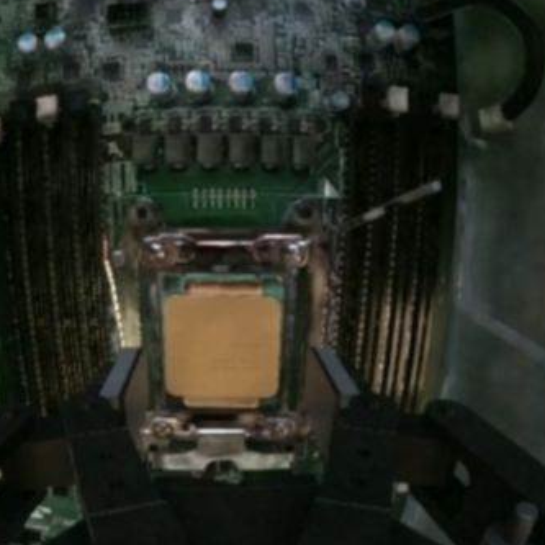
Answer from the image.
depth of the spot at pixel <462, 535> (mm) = 89
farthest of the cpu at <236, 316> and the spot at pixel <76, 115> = cpu at <236, 316>
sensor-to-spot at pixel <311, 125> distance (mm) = 164
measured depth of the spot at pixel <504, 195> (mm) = 144
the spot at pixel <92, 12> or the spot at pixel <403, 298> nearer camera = spot at pixel <92, 12>
